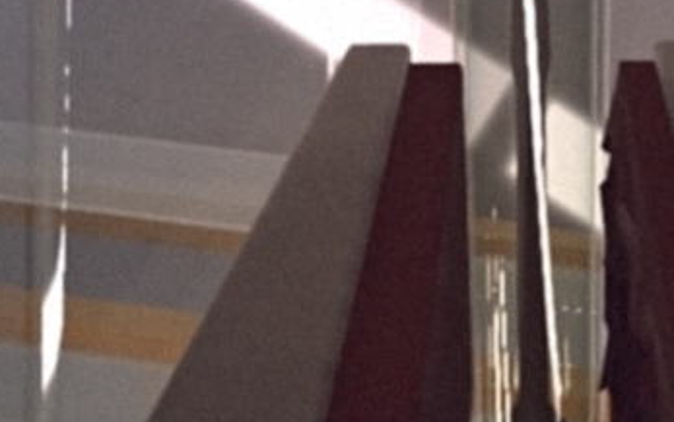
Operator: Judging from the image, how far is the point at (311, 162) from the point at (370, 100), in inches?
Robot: 0.3
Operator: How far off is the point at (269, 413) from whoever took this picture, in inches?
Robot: 1.7
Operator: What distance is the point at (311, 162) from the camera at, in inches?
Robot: 2.4
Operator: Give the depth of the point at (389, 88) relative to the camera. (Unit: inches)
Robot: 2.7
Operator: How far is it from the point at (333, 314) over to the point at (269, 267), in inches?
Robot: 0.2
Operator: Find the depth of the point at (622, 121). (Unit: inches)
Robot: 2.6
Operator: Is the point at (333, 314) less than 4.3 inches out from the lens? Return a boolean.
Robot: True
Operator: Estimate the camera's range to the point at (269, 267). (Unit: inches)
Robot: 2.0
